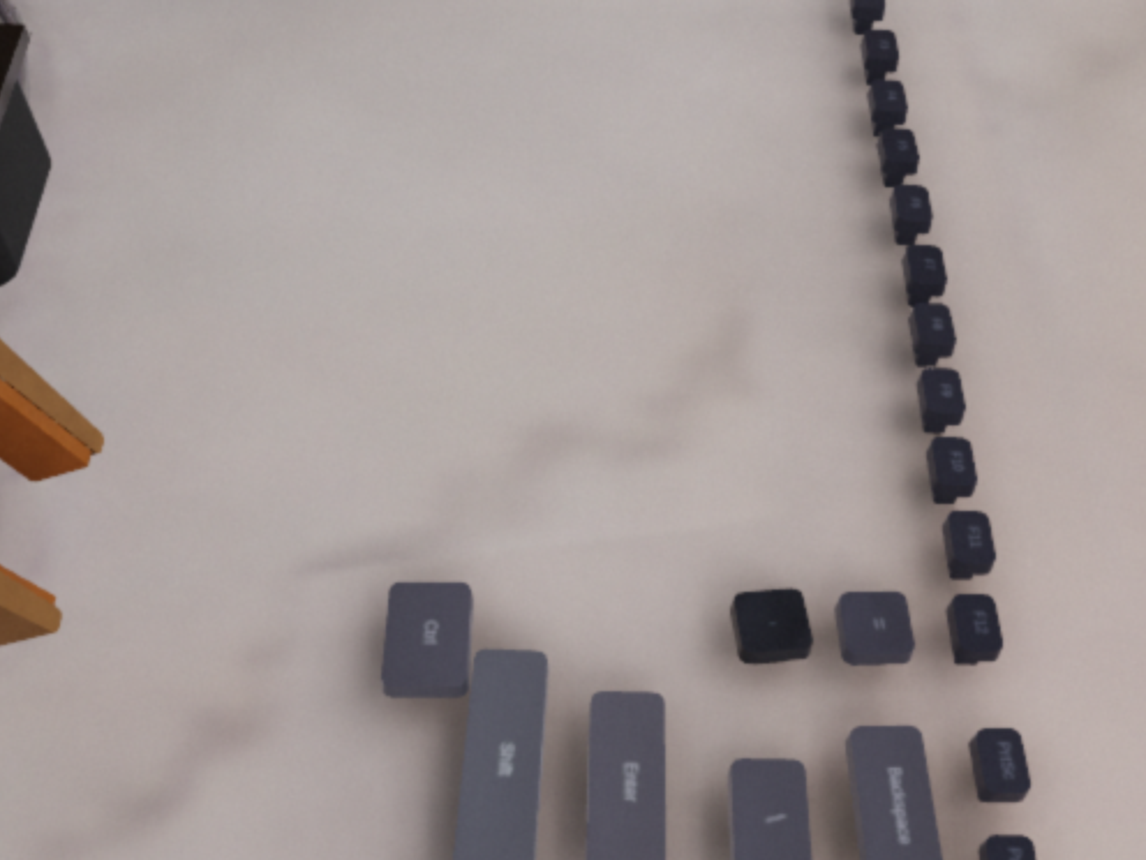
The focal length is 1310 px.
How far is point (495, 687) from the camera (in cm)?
26.6
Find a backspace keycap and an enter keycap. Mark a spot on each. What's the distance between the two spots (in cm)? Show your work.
Backspace keycap: at (893, 835), depth ≈ 25.7 cm
Enter keycap: at (611, 851), depth ≈ 25.0 cm
Offset across the image ≈ 5.5 cm
Depth offset = 25.7 - 25.0 = 0.7 cm
Total distance = sqrt(offset across the image^2 + depth offset^2) = sqrt(5.5^2 + 0.7^2) = 5.5 cm
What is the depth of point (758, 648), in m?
0.277
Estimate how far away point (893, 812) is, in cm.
26.0
